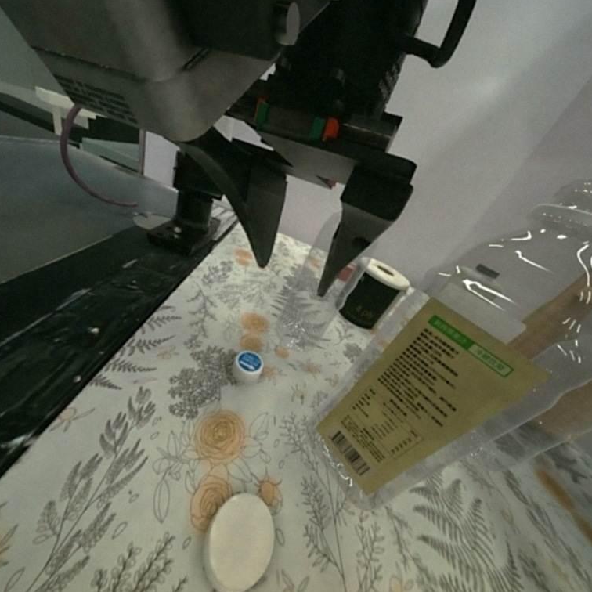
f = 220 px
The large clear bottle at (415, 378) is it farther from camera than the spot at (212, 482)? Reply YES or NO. NO
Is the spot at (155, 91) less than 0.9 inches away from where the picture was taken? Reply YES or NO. NO
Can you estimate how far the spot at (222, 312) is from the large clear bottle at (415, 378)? The real-world distance between the large clear bottle at (415, 378) and the spot at (222, 312) is approximately 9.4 inches.
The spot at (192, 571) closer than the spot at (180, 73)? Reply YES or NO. NO
